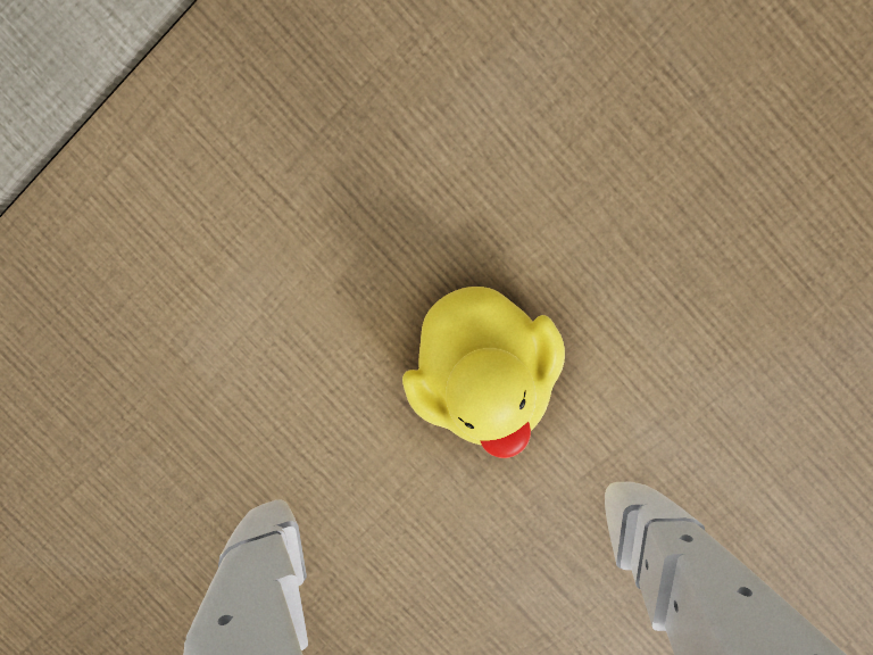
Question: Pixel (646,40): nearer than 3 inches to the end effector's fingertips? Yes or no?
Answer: no

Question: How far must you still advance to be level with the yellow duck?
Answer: 0.7 inches

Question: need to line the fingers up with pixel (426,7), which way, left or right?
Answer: left

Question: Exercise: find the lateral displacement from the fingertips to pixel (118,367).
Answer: left 3.5 inches

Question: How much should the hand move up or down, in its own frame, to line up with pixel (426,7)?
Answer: up 2.8 inches

